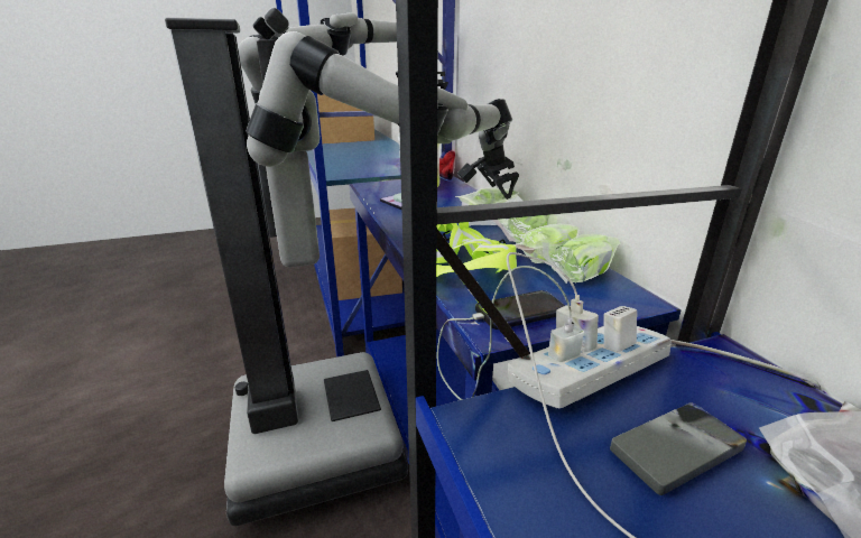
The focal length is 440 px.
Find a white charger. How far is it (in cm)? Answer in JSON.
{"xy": [581, 319], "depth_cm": 61.6}
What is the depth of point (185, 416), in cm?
159.5
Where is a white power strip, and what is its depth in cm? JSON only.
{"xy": [556, 377], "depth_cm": 56.2}
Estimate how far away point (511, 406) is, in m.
0.570
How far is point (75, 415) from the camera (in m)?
1.600
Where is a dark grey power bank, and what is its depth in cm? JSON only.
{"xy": [646, 452], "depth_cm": 48.3}
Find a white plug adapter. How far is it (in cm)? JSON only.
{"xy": [619, 328], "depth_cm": 61.0}
